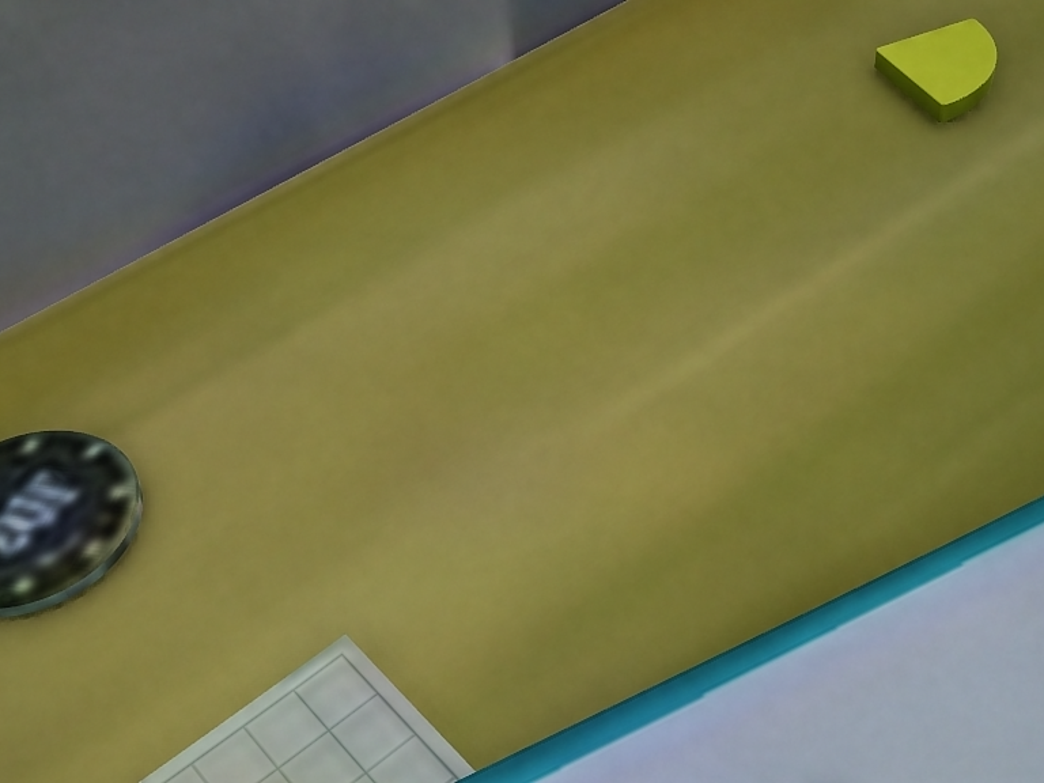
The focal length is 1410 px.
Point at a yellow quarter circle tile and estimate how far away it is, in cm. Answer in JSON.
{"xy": [944, 55], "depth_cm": 31.2}
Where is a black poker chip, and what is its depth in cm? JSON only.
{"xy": [31, 490], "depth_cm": 24.8}
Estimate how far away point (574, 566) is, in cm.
22.9
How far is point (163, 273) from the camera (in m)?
0.293
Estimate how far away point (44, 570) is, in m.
0.234
